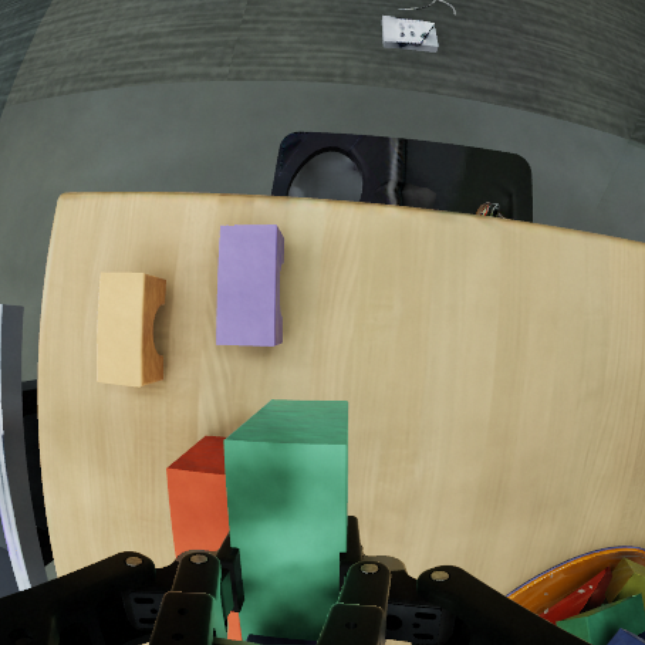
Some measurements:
- lens-to-purple small arch block @ 249,313 distance: 24.2 centimeters
- direct distance the purple small arch block @ 249,313–the green arch block @ 304,488: 14.6 centimeters
- the green arch block @ 304,488 depth value: 11.2 centimeters
- the small wooden arch block @ 131,362 depth: 24.3 centimeters
- estimated 3D distance, the spot at 551,557 to the small wooden arch block @ 131,362: 36.9 centimeters
